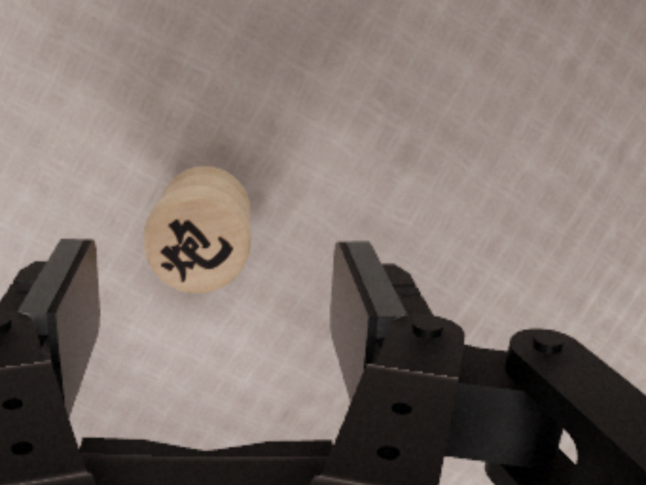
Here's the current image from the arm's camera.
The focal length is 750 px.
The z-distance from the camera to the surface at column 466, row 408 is 11 cm.
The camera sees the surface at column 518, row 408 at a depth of 11 cm.
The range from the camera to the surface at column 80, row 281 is 14 cm.
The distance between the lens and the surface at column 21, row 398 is 8 cm.
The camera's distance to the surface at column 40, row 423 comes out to 8 cm.
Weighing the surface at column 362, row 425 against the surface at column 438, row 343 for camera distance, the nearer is the surface at column 362, row 425.
